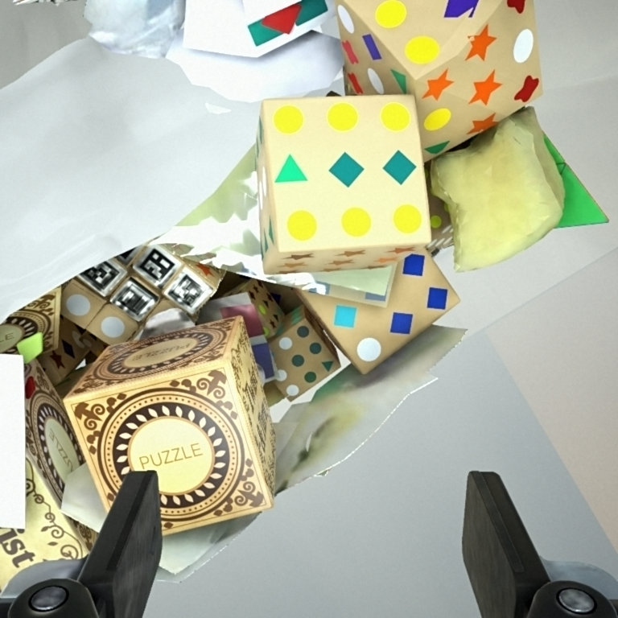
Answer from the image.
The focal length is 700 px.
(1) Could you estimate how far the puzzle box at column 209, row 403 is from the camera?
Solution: 237 millimetres
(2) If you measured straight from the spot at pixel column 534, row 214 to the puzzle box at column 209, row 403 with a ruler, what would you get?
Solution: 144 millimetres
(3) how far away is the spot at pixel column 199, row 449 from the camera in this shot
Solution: 242 millimetres
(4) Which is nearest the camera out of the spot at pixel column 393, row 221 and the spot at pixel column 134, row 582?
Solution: the spot at pixel column 134, row 582
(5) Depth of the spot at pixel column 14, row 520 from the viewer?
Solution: 244 millimetres
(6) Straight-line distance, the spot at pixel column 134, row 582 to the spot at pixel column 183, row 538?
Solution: 138 millimetres
